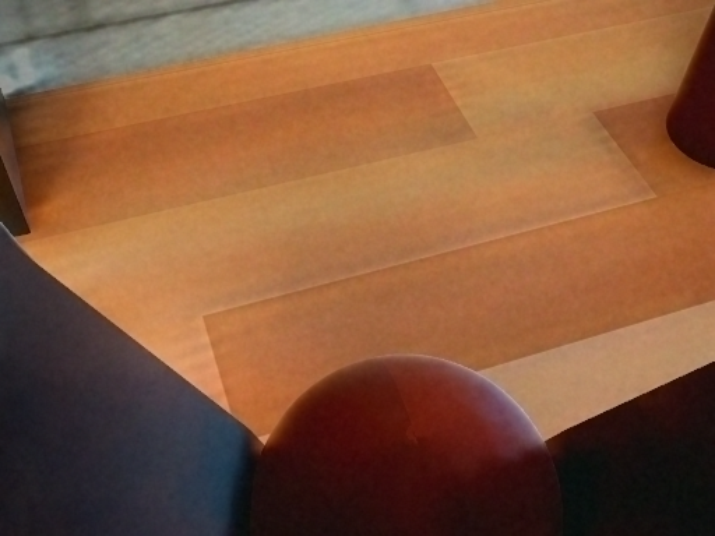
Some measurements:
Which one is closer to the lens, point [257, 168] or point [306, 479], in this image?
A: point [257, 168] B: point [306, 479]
B: point [306, 479]
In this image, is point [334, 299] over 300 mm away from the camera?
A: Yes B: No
B: No
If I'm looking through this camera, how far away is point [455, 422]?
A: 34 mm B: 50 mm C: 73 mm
C: 73 mm
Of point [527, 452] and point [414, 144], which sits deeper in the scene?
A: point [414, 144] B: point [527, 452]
A: point [414, 144]
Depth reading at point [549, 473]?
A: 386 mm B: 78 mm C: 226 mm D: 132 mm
B: 78 mm
